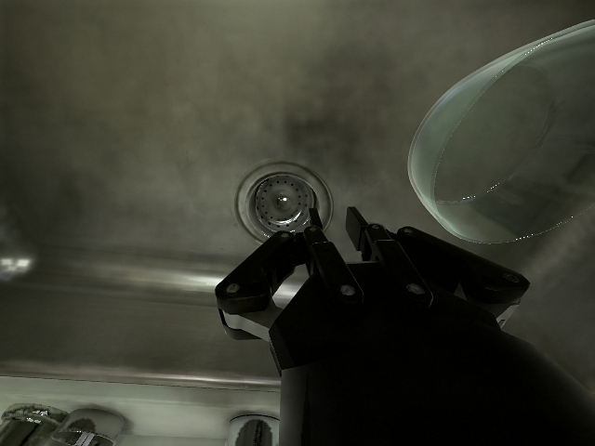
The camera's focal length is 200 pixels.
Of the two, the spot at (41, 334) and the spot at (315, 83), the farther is the spot at (41, 334).
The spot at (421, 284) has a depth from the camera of 77 millimeters.
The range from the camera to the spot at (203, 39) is 159 millimeters.
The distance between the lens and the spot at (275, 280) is 112 millimeters.
